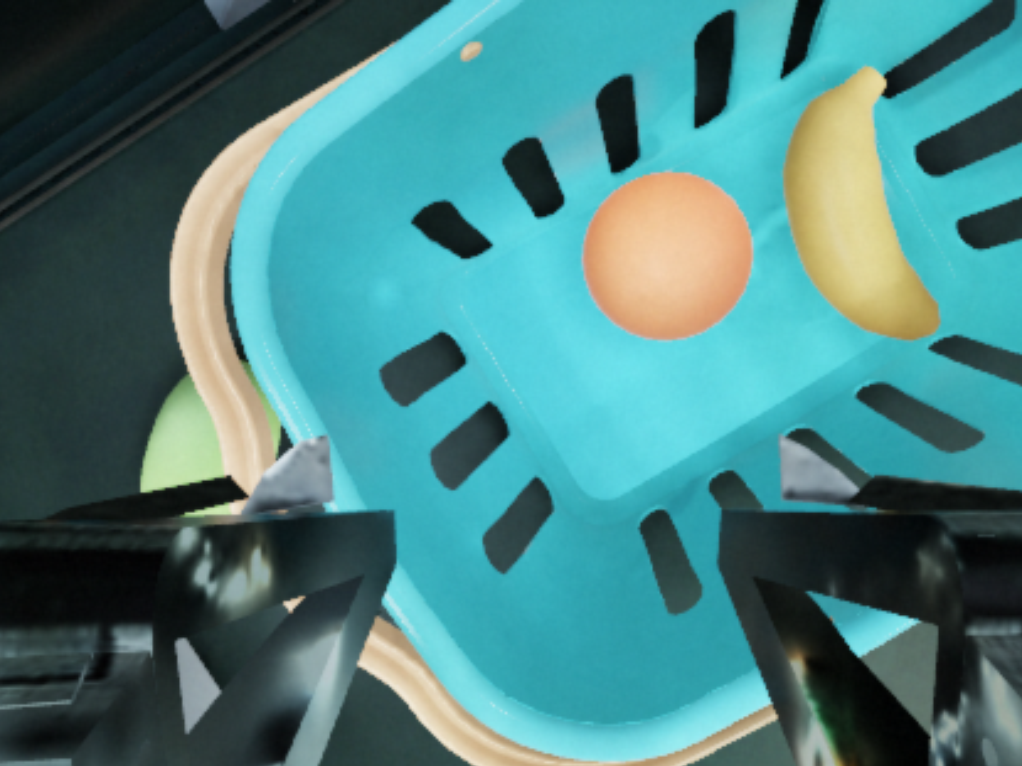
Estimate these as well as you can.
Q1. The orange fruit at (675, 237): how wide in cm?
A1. 5.8

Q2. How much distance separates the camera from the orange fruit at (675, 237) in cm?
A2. 27.1

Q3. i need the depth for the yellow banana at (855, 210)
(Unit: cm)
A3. 28.8

